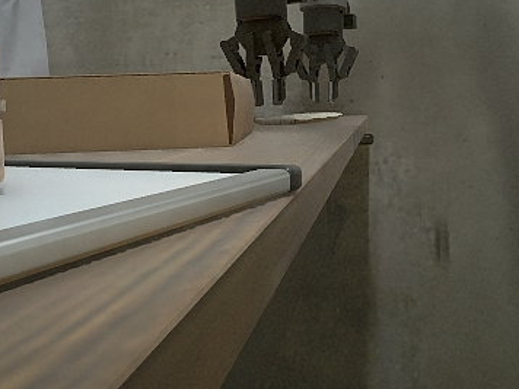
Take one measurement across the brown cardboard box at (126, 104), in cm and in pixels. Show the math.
Actual size ≈ 6.3 cm
Endpoints: (125, 74), (128, 149)
Size in the image = √((128 − 125)² + (149 − 74)²) = 75 px
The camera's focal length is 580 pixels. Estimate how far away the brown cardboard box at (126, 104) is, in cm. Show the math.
Distance = focal length × actual size ÷ size in the image = 580 × 6.3 ÷ 75 = 48.7 cm
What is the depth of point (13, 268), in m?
0.122
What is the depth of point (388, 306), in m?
1.264
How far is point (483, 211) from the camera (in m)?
1.221
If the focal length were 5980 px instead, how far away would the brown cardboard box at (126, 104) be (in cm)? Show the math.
Distance = focal length × actual size ÷ size in the image = 5980 × 6.3 ÷ 75 = 502.3 cm
